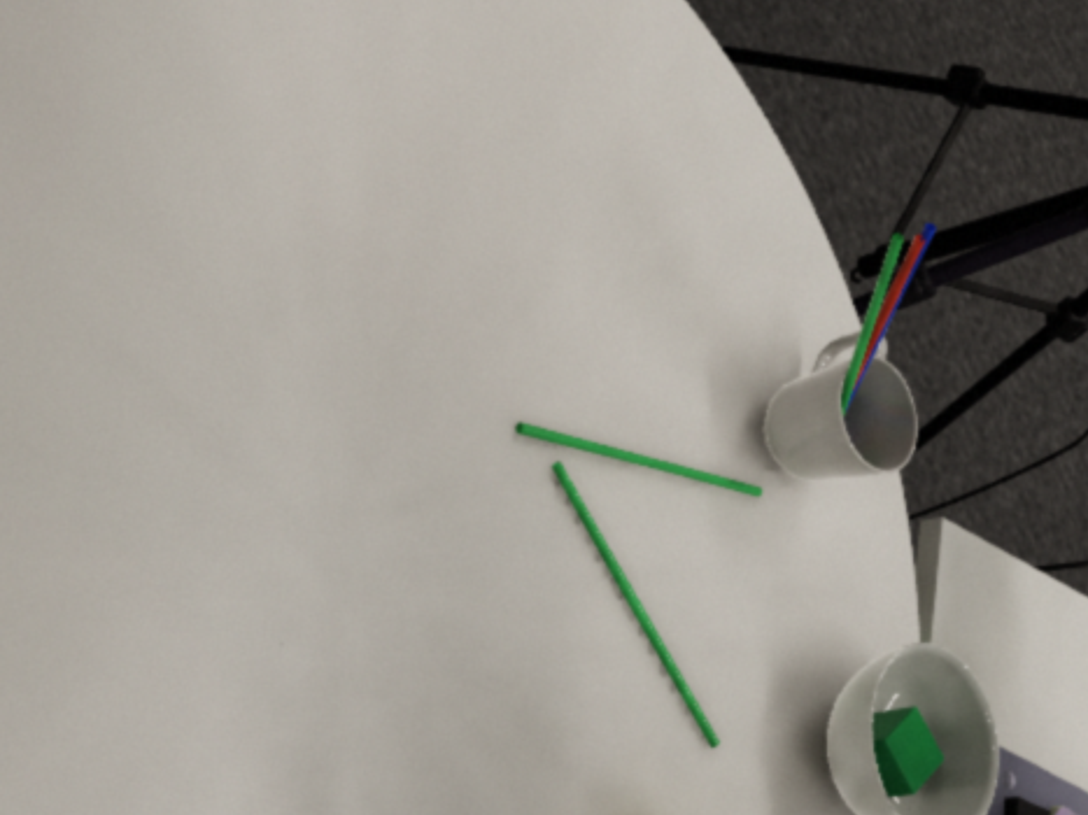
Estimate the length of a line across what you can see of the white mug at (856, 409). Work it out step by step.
Physical size ~ 11.8 cm
Edges: (769, 451), (906, 386)
Apparent size = sqrt((906 - 769)**2 + (451 - 386)**2) = 152 px
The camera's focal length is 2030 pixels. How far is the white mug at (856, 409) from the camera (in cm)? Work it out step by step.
Depth = focal length * physical size / apparent size = 2030 * 11.8 / 152 = 157.6 cm
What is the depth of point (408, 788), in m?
1.32
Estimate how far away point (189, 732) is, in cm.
122.0
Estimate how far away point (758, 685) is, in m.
1.55
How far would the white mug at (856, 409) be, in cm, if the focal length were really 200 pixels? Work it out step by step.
Depth = focal length * physical size / apparent size = 200 * 11.8 / 152 = 15.5 cm
